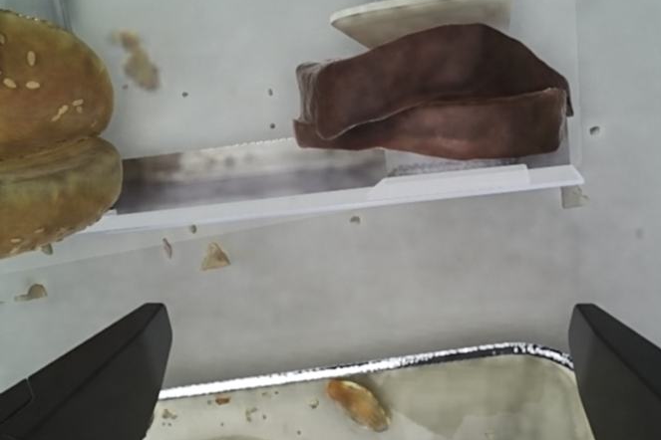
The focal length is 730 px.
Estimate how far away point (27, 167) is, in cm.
18.6
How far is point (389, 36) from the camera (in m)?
0.180
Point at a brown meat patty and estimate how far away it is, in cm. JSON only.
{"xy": [500, 132], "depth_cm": 15.6}
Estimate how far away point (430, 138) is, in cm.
16.2
